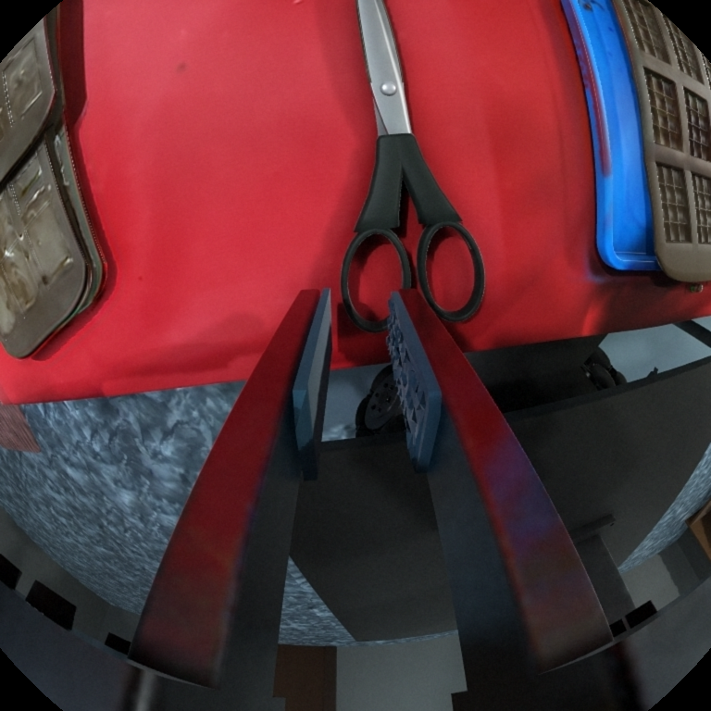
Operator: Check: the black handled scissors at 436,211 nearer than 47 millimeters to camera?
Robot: No
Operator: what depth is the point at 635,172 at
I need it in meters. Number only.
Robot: 0.081
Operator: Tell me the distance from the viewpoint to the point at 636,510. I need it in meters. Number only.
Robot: 0.272
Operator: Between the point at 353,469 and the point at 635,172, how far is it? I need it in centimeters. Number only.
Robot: 22.5
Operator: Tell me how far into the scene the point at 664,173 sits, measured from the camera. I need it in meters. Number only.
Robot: 0.077
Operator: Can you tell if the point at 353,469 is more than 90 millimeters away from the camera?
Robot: Yes
